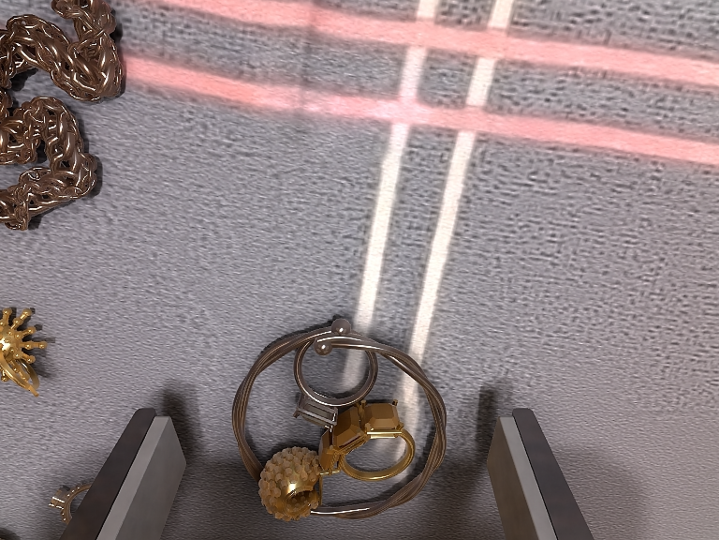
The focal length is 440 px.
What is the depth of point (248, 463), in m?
0.113
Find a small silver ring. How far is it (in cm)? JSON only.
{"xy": [65, 498], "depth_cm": 11.6}
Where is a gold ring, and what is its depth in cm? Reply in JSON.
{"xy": [385, 414], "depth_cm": 10.5}
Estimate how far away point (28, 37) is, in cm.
8.1
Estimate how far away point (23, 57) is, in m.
0.082
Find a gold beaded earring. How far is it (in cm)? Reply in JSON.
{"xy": [291, 475], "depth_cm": 10.5}
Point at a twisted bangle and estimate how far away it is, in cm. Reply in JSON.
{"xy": [338, 337], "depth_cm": 9.6}
